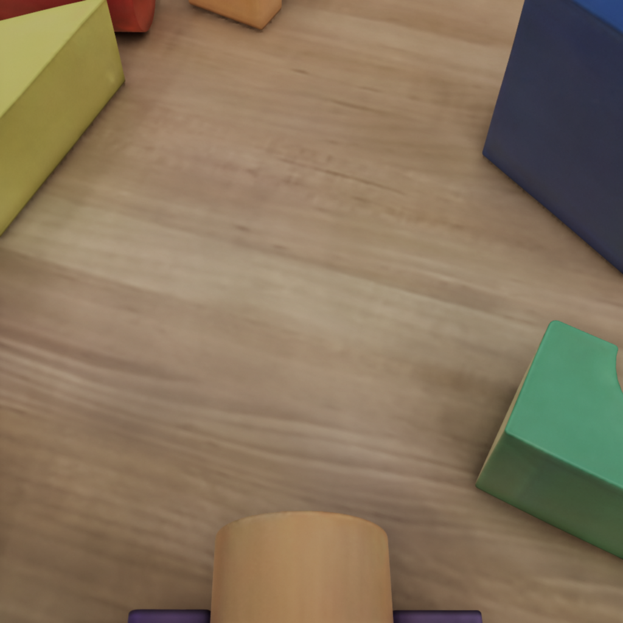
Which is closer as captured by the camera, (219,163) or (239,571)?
(239,571)

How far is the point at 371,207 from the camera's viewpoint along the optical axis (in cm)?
26.7

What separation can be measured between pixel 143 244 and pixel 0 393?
2.68 inches

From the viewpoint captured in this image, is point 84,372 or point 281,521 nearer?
point 281,521

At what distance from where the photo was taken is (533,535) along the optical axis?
0.204 metres

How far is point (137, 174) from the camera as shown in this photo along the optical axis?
27.6 cm

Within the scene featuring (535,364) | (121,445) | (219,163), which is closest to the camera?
(535,364)

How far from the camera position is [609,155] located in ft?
0.746

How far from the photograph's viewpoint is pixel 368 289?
0.248 metres

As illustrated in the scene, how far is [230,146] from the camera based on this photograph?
28.3 centimetres

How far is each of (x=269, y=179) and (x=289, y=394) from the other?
0.088m

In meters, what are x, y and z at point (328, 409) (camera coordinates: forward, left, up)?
(0.225, -0.005, -0.030)

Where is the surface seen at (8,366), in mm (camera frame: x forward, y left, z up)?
(233, 95, -17)

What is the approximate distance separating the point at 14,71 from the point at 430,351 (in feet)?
0.544

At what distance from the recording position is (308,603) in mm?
140

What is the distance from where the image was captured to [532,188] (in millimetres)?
265

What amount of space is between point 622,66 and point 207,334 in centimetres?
14.5
